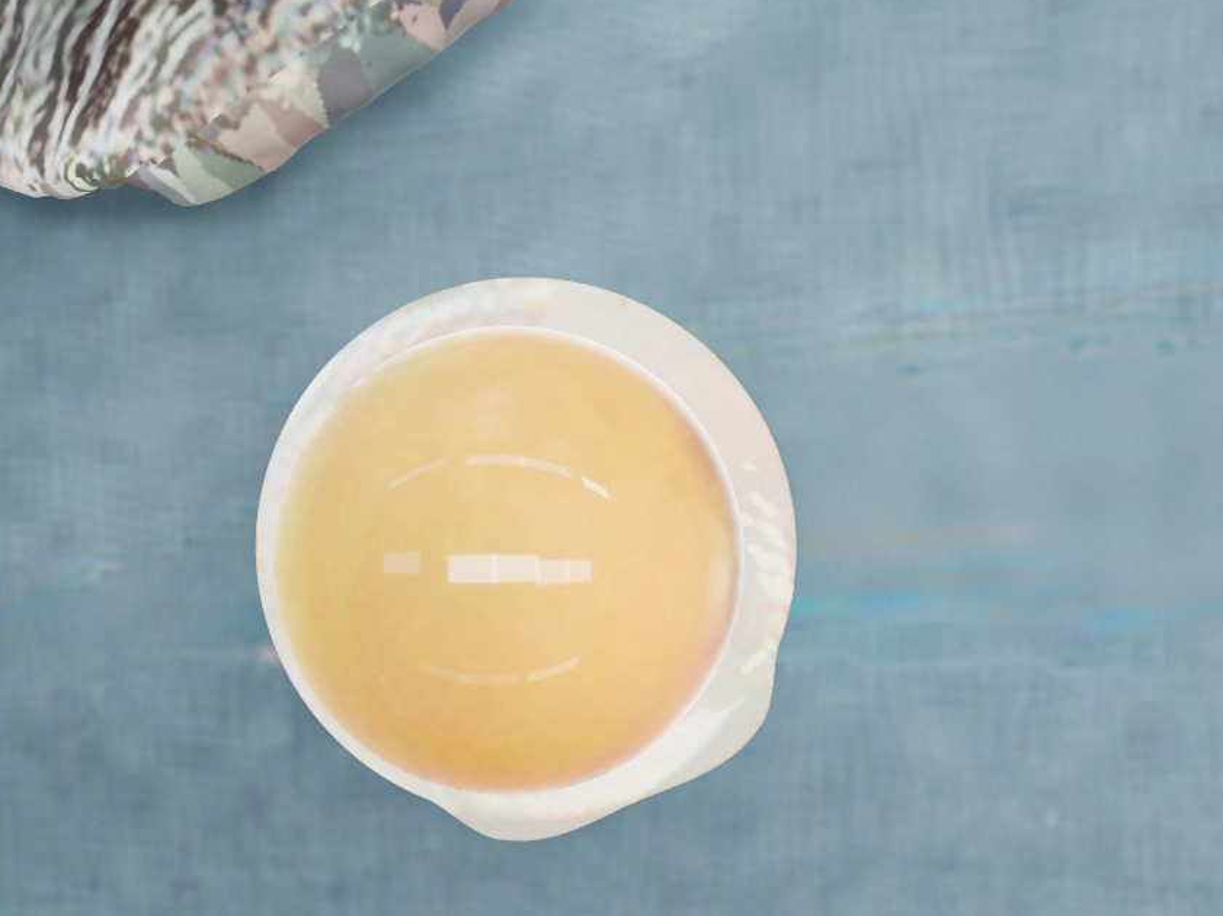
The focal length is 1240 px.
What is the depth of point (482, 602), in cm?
15.1
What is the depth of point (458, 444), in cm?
15.5
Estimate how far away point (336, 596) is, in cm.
15.8
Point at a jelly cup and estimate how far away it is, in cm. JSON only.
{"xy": [563, 611], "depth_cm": 15.2}
